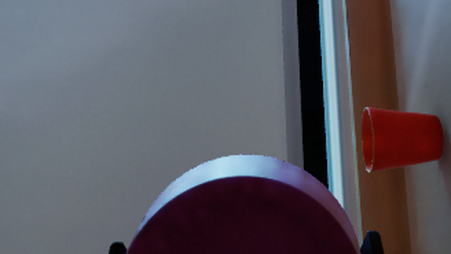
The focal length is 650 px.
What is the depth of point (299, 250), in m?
0.14
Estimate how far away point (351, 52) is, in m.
1.00
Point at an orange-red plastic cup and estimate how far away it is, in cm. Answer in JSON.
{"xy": [424, 135], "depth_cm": 73.5}
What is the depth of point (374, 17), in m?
1.02
